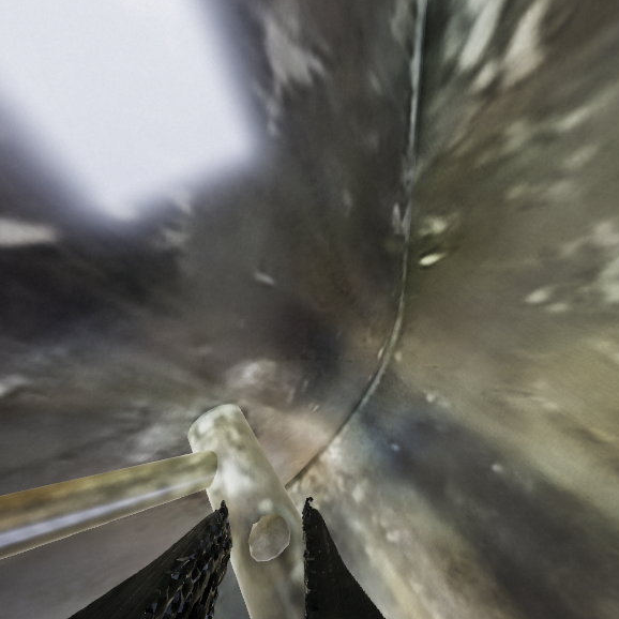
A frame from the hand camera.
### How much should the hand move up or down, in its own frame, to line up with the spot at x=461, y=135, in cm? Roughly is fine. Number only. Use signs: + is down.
-16

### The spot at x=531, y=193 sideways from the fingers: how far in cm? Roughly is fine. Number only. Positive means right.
12

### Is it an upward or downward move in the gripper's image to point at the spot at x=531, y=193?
up

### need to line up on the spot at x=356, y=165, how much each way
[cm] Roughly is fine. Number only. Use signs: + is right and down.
4, -15

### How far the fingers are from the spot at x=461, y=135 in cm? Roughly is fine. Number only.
19

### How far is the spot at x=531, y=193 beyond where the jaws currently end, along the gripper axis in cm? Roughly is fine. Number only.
3

